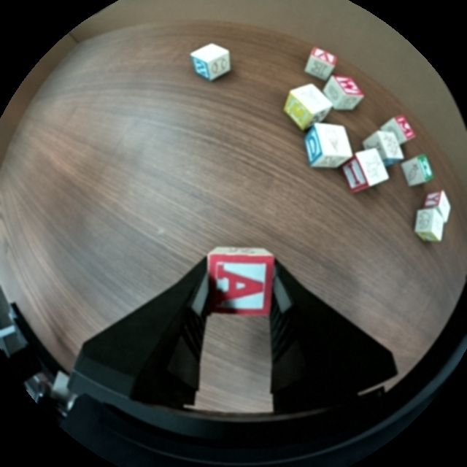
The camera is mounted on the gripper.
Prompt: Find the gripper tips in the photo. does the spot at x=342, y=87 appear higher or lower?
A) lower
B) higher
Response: B

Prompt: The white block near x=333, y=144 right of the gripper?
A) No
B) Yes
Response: B

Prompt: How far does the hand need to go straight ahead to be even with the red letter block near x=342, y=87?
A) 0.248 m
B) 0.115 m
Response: B

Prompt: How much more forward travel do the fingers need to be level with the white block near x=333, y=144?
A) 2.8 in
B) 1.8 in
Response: A

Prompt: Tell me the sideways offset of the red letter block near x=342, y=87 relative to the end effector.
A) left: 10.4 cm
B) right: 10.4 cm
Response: B

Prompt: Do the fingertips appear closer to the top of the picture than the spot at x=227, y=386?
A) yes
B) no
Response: A

